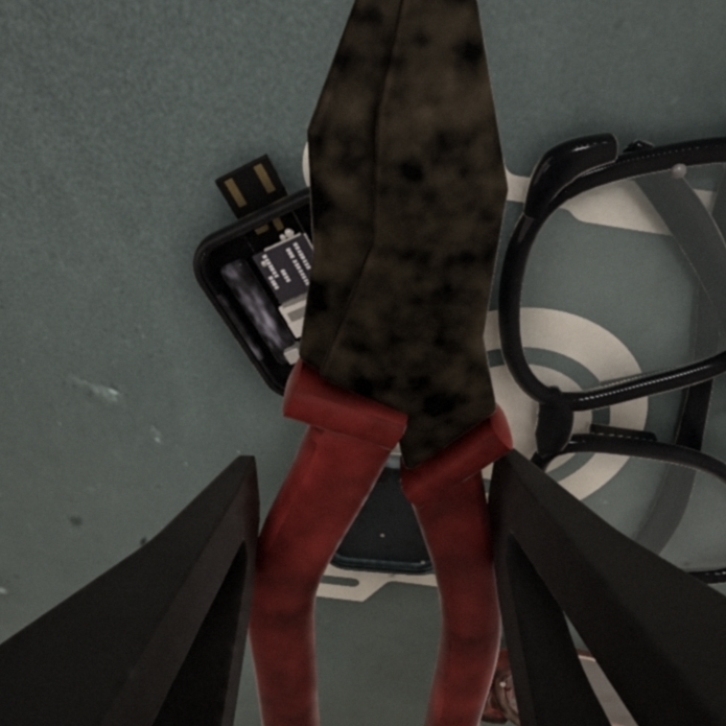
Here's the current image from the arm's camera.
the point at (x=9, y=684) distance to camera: 5.4 cm.
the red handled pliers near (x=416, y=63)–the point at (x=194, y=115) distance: 7.8 cm.
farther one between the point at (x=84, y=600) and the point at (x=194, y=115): The point at (x=194, y=115).
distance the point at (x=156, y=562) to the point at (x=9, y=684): 2.2 cm.
